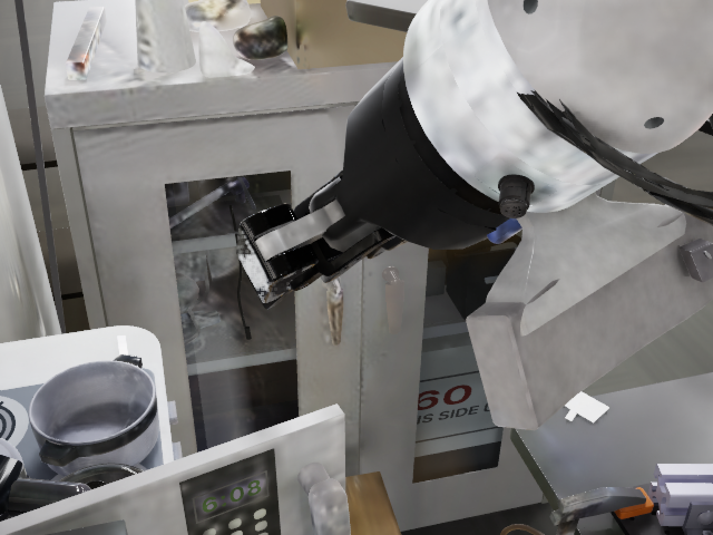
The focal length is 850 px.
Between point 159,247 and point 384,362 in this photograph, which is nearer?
point 159,247

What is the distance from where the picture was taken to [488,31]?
24.5cm

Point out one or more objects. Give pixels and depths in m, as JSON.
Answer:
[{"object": "grey pot", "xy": [90, 426], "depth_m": 0.917}, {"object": "long thin bar", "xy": [79, 68], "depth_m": 1.198}, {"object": "flat white rectangle", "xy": [580, 402], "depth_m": 1.026}]

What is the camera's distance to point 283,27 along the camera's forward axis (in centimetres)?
126.4

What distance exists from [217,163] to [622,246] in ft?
3.417

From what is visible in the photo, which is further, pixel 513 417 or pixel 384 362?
pixel 384 362

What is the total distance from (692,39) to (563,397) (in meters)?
0.118

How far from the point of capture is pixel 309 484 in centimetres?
42.0

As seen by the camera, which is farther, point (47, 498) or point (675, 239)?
point (47, 498)

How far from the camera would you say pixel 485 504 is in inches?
74.08

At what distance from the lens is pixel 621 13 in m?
0.215

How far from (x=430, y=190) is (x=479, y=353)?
0.202ft

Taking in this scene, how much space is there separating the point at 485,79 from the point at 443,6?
1.27 inches

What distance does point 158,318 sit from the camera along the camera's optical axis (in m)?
1.401

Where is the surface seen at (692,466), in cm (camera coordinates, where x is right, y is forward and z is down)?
(34.0, 86.4, 20.1)

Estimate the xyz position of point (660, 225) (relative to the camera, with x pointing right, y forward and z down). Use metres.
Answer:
(0.110, 0.309, -0.015)

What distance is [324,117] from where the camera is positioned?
1287mm

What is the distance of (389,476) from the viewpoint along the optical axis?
1752mm
